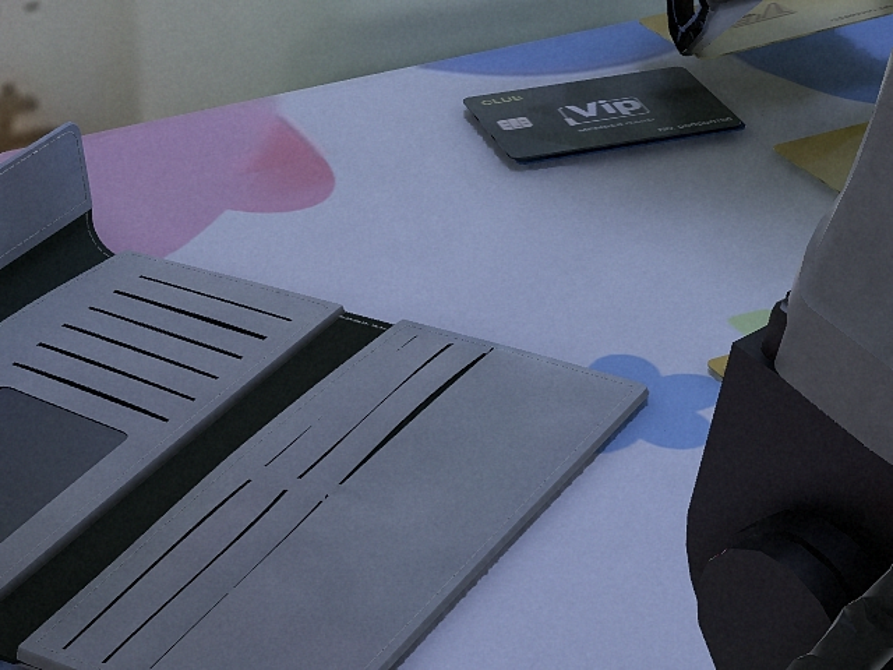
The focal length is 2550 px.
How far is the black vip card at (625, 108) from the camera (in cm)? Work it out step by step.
Actual span ≈ 8.6 cm
Edges: (485, 129), (714, 95)
Span in pixels = √((714 - 485)² + (129 - 95)²) = 232 px
Distance = focal length × actual span / span in pixels = 2550 × 8.6 / 232 = 94.5 cm
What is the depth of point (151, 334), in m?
0.755
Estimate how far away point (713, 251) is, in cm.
81.4
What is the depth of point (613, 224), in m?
0.833
